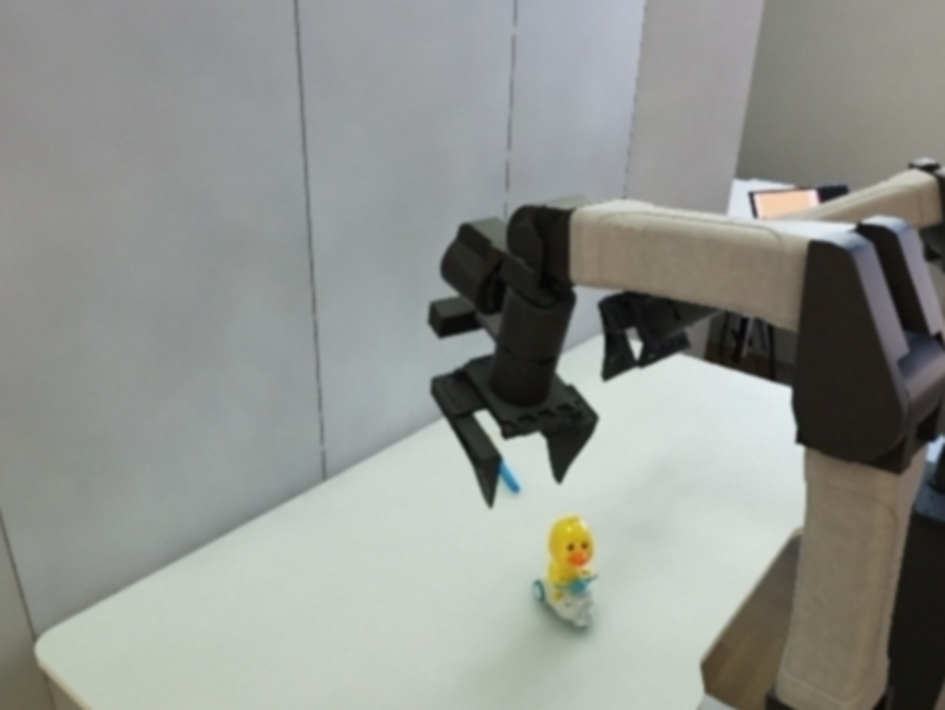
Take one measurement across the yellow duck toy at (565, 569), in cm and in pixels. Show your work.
Real span ≈ 11.5 cm
Endpoints: (561, 615), (570, 516)
Span in pixels = √((570 − 561)² + (615 − 516)²) = 99 px
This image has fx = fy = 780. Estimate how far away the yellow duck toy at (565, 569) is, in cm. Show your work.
Depth = focal length × real span ÷ span in pixels = 780 × 11.5 ÷ 99 = 90.6 cm
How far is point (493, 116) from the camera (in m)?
1.182
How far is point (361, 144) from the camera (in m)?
0.991
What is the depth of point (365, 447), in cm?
117.6
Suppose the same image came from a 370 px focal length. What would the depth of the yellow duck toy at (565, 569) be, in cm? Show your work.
Depth = focal length × real span ÷ span in pixels = 370 × 11.5 ÷ 99 = 43.0 cm
